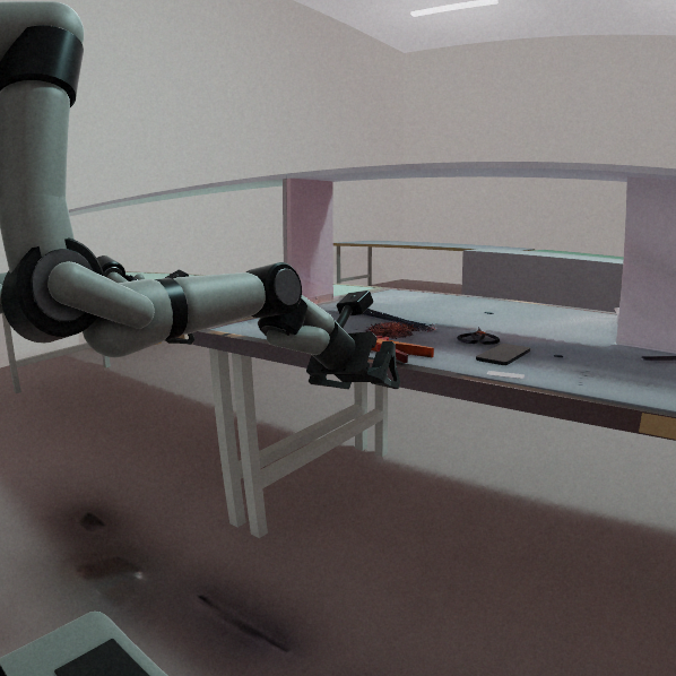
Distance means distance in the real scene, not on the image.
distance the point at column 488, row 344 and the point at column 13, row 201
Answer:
99.8 cm
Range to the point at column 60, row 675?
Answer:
72.5 cm
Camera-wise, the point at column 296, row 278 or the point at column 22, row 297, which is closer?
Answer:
The point at column 22, row 297
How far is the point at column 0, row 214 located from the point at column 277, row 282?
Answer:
32.6 cm
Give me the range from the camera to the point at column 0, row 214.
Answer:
38.0 cm
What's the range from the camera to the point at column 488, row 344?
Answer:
114.0 cm
